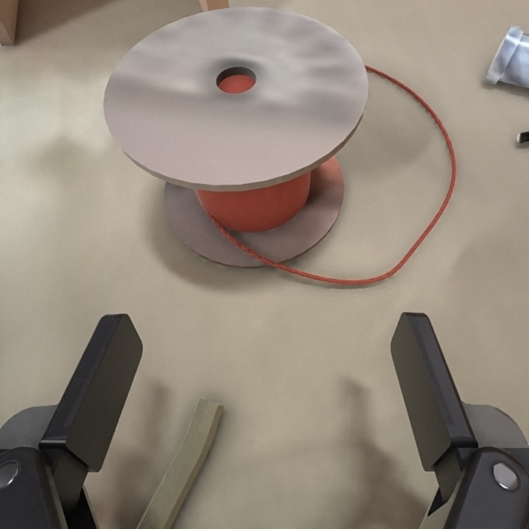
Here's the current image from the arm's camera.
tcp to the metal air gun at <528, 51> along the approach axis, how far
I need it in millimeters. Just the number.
184
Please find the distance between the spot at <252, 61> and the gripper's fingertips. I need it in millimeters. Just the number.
109
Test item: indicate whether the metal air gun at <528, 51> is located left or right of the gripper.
right
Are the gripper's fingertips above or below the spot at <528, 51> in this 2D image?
Below
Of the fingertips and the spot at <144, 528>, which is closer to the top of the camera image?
The fingertips
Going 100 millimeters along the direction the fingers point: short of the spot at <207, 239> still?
No
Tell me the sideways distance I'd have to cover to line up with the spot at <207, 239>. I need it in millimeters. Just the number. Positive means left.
+39
